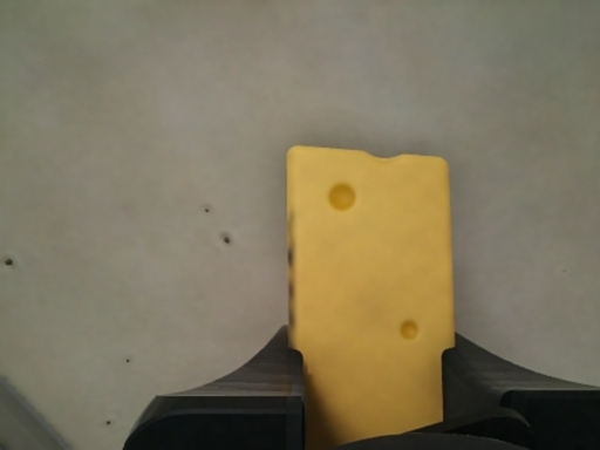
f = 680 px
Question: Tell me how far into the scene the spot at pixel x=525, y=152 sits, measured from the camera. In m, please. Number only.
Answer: 0.17

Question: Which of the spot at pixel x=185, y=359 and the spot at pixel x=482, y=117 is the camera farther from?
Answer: spot at pixel x=185, y=359

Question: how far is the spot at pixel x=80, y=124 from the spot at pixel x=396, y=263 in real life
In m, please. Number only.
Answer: 0.09

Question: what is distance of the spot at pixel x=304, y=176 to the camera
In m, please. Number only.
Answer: 0.14

